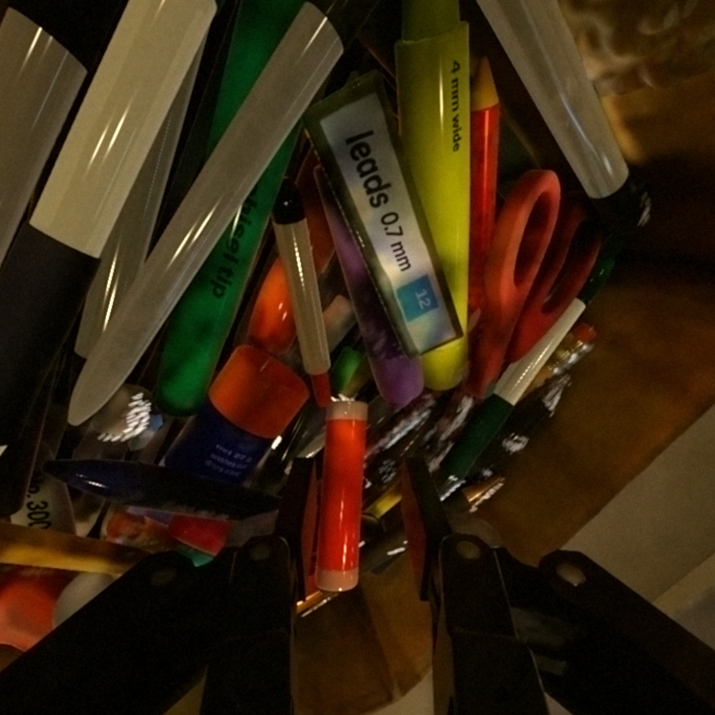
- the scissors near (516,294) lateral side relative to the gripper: right
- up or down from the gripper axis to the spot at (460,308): up
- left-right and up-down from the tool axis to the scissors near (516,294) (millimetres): 48 right / 61 up
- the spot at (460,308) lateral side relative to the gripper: right
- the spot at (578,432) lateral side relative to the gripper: right
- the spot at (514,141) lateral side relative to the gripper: right
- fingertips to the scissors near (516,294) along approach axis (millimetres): 11
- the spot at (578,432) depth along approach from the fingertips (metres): 0.025
